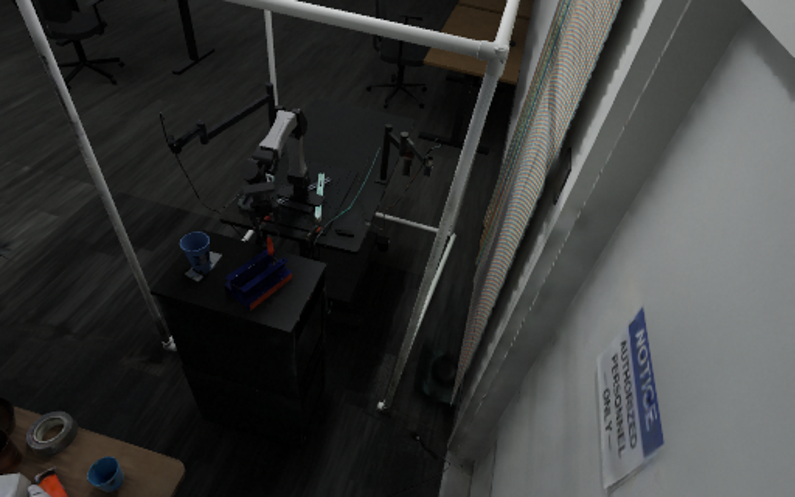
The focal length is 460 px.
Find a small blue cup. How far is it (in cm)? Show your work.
Pixel: (111, 474)
Edge pixels: (94, 462), (118, 487)
Size in pixels = sqrt((118 - 94)^2 + (487 - 462)^2) = 35 px
True size: about 9.9 cm
Depth = focal length * true size / size in pixels = 460 * 9.9 / 35 = 130.1 cm
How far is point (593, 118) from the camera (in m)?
1.115
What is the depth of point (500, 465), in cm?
165.7
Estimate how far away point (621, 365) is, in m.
0.890
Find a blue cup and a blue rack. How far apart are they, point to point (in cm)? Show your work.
Blue cup: pixel (191, 243), depth: about 155.9 cm
Blue rack: pixel (250, 286), depth: about 147.7 cm
Difference in the image plane: about 26.6 cm
Depth difference = 155.9 - 147.7 = 8.2 cm
Total distance = sqrt(difference in the image plane^2 + depth difference^2) = sqrt(26.6^2 + 8.2^2) = 27.8 cm
